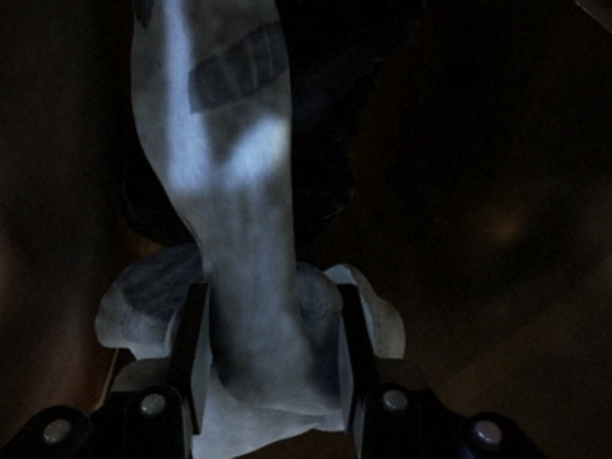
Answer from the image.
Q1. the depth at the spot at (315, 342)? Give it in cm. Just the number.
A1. 11.7

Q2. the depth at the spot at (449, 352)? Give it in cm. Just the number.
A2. 23.3

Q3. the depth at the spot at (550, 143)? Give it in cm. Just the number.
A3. 18.1

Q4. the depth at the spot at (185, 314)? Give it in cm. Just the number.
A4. 11.6

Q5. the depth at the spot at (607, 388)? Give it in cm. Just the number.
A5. 15.7

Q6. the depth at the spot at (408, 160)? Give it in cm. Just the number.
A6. 30.3

